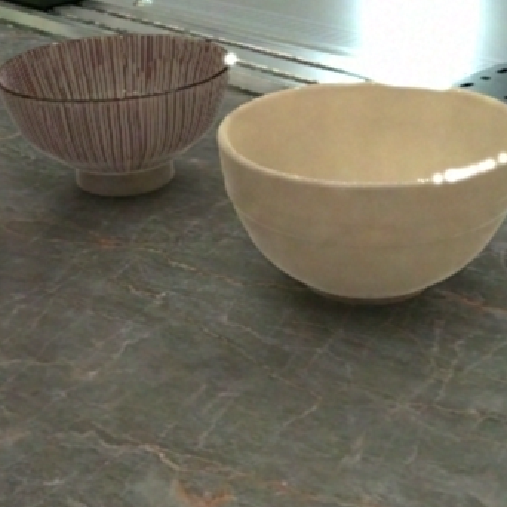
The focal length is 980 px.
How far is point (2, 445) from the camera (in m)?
0.31
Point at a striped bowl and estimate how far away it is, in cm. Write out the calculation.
Position in the image: (141, 119)
Edges: (9, 114), (219, 114)
Span in pixels = 219 - 9 = 210 px
True span ≈ 9.7 cm
Distance from the camera = focal length · true span / span in pixels = 980 · 9.7 / 210 = 45.3 cm
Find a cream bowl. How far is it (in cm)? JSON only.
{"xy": [295, 178], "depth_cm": 32.5}
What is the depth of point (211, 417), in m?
0.32
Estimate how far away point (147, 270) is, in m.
0.41
